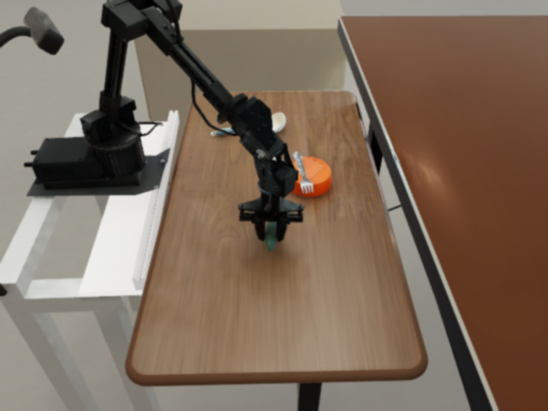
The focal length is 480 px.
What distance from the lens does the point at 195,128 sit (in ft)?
3.443

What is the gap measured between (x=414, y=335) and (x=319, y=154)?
1.430 ft

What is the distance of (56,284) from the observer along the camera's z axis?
2.627 feet

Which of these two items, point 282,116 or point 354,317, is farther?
point 282,116

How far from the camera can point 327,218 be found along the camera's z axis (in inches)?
32.90

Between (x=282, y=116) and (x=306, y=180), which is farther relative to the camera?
(x=282, y=116)

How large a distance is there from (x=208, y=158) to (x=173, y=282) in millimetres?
317

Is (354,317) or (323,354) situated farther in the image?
(354,317)

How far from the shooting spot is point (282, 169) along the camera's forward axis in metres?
0.671

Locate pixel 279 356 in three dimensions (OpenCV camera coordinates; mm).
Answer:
(7, 201, 637)

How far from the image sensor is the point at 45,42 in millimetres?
579

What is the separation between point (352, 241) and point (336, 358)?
21.8 centimetres

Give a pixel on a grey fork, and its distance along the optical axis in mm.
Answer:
(300,165), 894 mm

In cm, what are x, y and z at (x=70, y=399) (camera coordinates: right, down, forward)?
(-42.7, 40.7, 100.6)

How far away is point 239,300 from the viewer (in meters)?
0.706

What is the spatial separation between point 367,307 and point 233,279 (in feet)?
0.673

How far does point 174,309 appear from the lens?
694 mm

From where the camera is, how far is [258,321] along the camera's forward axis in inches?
26.71
